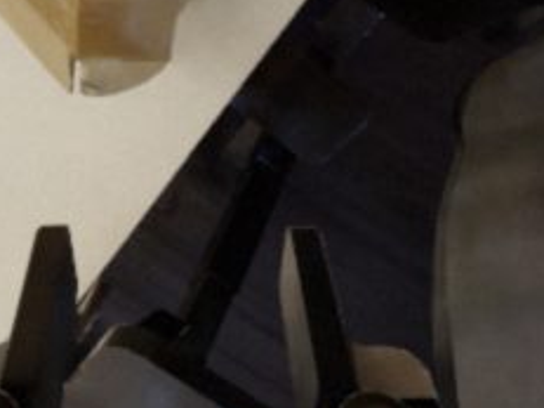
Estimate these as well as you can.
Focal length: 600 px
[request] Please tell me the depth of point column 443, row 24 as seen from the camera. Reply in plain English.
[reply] It's roughly 59.9 cm from the lens.
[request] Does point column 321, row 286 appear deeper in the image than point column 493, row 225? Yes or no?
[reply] no
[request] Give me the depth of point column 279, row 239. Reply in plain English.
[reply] Roughly 159.4 cm.
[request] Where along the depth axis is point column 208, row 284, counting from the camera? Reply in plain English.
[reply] Point column 208, row 284 sits about 70.0 cm away.
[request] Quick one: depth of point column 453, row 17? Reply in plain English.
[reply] The camera is 59.1 cm from point column 453, row 17.
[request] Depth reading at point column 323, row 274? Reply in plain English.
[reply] 11.4 cm from the camera.
